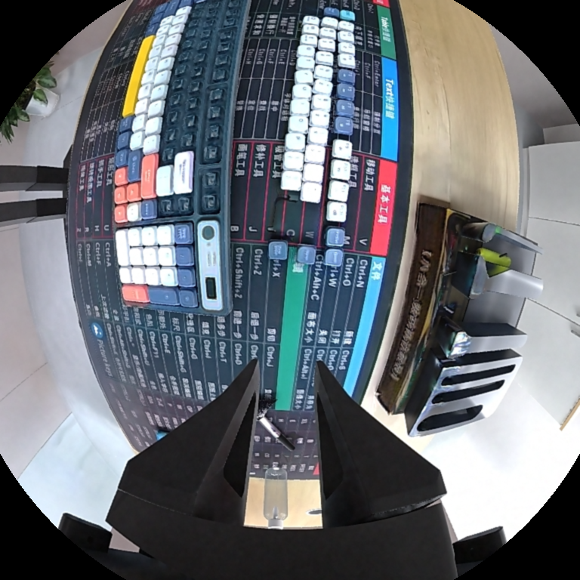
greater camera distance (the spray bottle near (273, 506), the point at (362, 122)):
The spray bottle near (273, 506).
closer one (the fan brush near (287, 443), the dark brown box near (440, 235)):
The dark brown box.
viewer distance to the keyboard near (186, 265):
7 inches.
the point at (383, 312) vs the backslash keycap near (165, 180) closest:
The backslash keycap near (165, 180).
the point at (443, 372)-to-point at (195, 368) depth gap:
3 inches.
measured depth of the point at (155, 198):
7 inches.
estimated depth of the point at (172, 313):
9 inches.
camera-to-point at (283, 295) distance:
9 inches.
